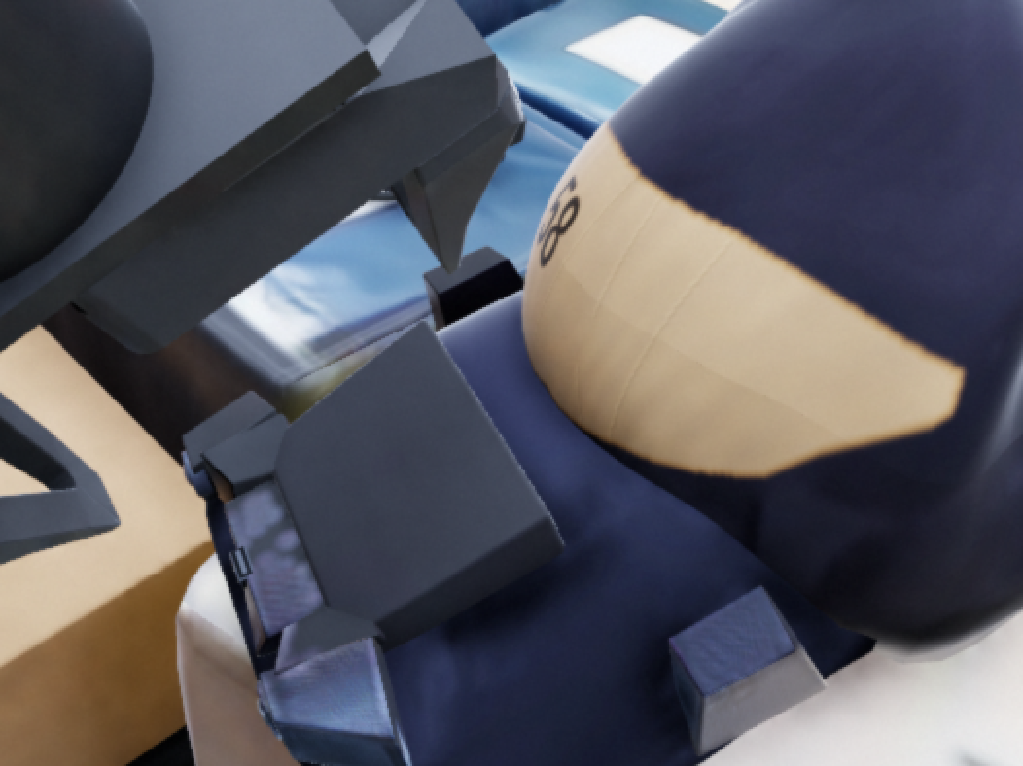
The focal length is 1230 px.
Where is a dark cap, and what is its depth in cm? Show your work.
Location: (691, 452)
Endpoints: (624, 102), (868, 652)
Size in pixels = sqrt((868 - 624)**2 + (652 - 102)**2) = 602 px
True size ~ 14.6 cm
Distance from the camera = focal length * true size / size in pixels = 1230 * 14.6 / 602 = 29.8 cm
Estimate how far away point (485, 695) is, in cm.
29.0
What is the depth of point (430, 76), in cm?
17.5
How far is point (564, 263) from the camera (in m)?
0.31
